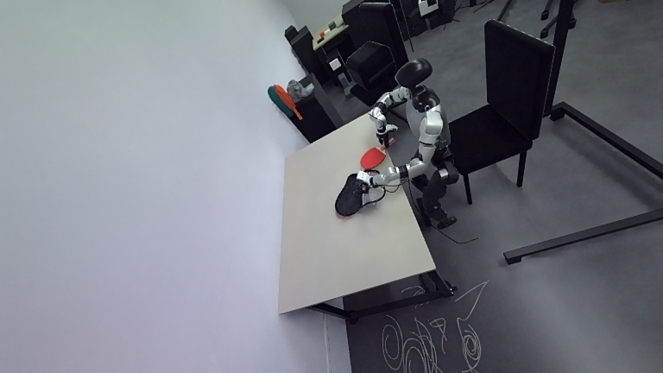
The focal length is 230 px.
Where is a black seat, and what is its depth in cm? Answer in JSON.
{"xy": [523, 95], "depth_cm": 111.1}
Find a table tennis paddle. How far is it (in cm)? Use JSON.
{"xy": [368, 157], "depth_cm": 139.6}
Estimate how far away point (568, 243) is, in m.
1.215
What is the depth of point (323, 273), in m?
1.136
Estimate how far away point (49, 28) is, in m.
0.779
